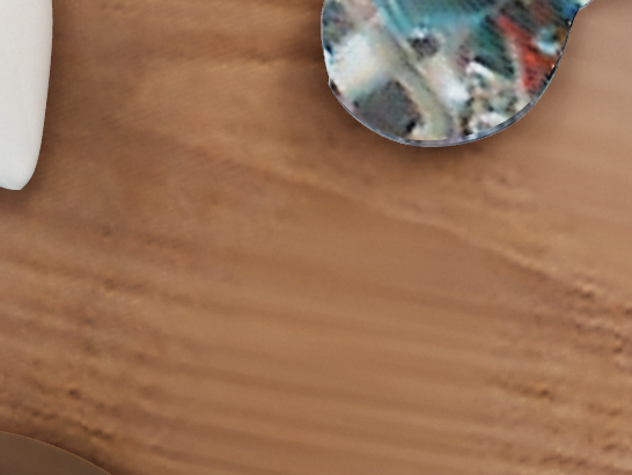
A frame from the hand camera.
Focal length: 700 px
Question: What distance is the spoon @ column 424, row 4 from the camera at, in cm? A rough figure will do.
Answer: 10cm.

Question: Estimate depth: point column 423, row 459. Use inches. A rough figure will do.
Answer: 4in.

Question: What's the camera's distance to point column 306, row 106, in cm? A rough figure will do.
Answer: 11cm.

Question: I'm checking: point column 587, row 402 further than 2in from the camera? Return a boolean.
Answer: True

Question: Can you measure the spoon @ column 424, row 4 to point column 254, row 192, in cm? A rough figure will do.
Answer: 4cm.

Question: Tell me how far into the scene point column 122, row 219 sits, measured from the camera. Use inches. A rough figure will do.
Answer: 4in.

